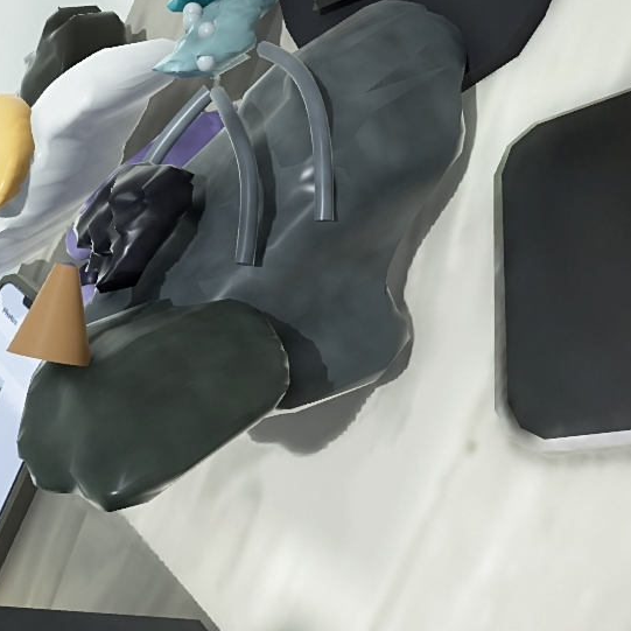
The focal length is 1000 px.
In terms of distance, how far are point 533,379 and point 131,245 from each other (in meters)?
0.10

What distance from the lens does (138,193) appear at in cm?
24.3

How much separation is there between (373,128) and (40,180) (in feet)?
0.44

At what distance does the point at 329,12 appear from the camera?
324mm

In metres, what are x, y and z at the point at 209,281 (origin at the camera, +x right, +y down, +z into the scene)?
(-0.025, -0.008, 0.234)

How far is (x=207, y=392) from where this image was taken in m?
0.20

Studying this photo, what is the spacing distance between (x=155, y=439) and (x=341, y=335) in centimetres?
7.1

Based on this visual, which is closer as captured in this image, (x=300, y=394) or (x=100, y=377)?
(x=100, y=377)

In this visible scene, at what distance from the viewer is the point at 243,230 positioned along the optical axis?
227 millimetres

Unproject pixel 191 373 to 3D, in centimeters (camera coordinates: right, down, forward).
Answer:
(-2.6, 1.2, 20.6)

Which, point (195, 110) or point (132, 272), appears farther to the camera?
point (195, 110)

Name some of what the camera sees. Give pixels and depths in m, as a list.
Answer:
- white toy duck (58, 161): 0.330 m

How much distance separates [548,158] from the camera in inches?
9.74

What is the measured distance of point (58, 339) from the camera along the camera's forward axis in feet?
0.67

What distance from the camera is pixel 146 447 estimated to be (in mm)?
190

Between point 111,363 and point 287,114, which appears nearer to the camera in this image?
point 111,363

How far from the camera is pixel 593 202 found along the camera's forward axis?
0.23m

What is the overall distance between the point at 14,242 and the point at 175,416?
173mm
